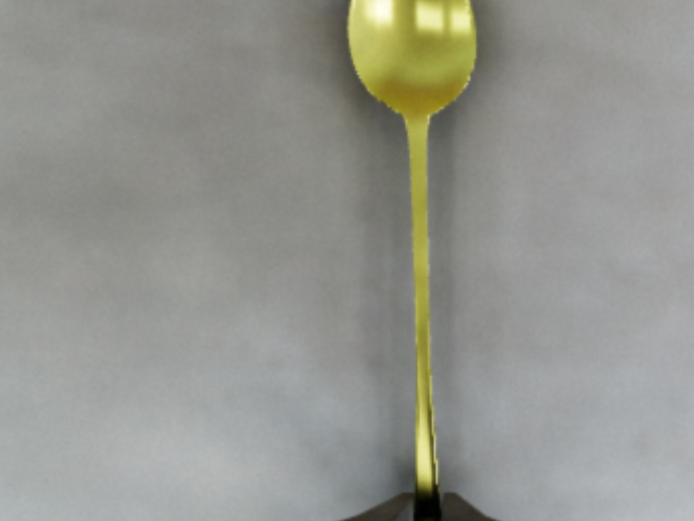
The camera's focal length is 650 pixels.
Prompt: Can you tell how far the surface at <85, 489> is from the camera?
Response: The depth is 15 cm.

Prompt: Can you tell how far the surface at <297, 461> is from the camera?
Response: The depth is 15 cm.

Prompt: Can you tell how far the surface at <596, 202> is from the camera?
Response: The depth is 14 cm.

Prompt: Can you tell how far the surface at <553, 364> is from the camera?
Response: The depth is 14 cm.

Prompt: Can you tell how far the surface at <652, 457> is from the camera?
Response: The depth is 14 cm.

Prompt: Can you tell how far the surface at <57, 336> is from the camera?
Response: The depth is 16 cm.

